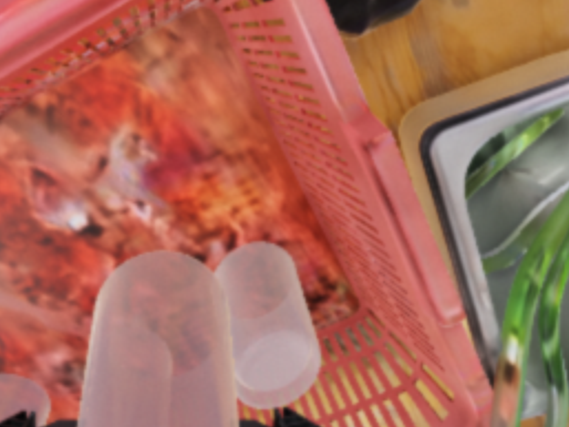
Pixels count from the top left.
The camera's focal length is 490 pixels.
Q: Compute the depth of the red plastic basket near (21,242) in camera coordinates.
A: 12.1 inches
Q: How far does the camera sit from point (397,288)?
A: 11.2 inches
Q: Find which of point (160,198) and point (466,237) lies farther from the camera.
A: point (160,198)
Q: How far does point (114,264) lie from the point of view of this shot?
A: 13.0 inches
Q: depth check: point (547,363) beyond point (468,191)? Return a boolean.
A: false
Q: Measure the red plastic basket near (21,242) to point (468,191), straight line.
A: 11.6 inches
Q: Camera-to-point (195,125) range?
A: 11.8 inches
